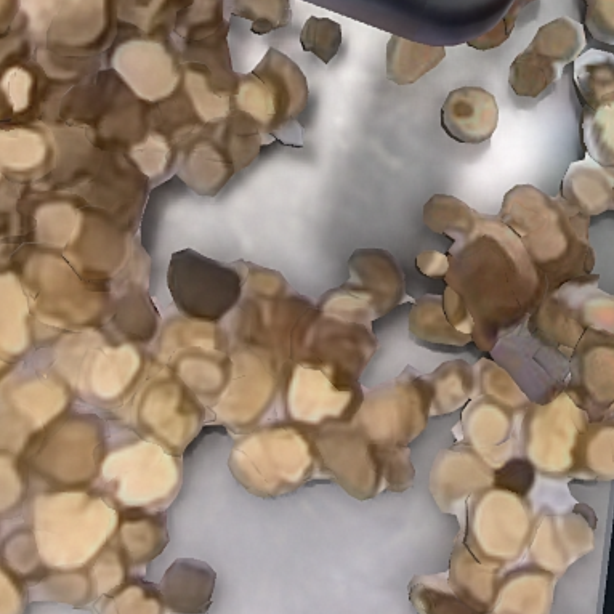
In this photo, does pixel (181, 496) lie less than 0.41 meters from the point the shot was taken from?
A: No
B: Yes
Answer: B: Yes
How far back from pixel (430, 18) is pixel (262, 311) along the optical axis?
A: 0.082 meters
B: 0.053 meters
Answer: A: 0.082 meters
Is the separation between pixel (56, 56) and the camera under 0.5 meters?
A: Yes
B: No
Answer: A: Yes
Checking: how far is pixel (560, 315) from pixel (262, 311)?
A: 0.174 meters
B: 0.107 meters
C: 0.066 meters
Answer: C: 0.066 meters
